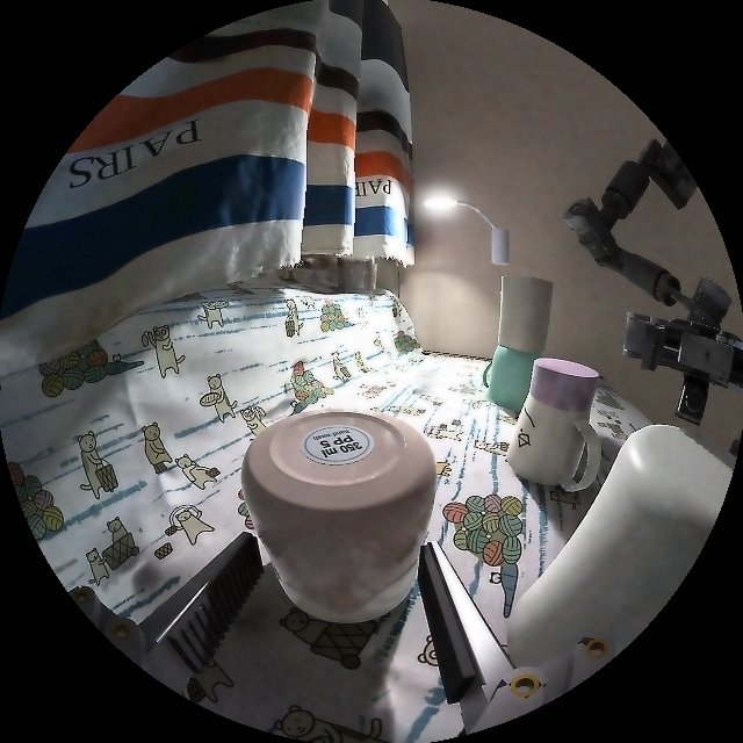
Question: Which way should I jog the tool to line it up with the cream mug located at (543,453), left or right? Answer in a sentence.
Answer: With respect to the fingers, the cream mug located at (543,453) is located on the right.

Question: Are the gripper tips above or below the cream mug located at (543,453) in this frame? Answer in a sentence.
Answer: In the frame, the gripper tips are below the cream mug located at (543,453).

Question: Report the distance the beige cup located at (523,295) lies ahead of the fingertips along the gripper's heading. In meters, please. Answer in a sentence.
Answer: Ignoring sideways offset, the beige cup located at (523,295) is ahead of the fingertips along the gripper's pointing direction by 0.193 m.

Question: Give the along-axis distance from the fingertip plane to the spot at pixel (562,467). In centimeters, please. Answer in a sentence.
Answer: Only counting the approach direction, the spot at pixel (562,467) is forward of the fingertip plane by 7.9 cm.

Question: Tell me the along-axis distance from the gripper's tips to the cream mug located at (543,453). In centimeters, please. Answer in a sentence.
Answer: The cream mug located at (543,453) lies ahead of the gripper tips, along the gripper axis, by 8.6 cm.

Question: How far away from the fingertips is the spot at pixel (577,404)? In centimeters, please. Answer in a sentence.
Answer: The distance separating the spot at pixel (577,404) from the fingertips is 20.2 cm.

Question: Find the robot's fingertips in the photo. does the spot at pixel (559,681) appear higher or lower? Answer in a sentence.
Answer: The spot at pixel (559,681) is lower in the photo.

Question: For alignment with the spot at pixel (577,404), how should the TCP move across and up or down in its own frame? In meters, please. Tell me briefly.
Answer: It's 0.182 m right and 0.056 m up.

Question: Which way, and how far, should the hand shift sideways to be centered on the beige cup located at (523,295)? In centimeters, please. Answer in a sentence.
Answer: I need to move sideways to line up with the beige cup located at (523,295), and the move is 21.8 cm right.

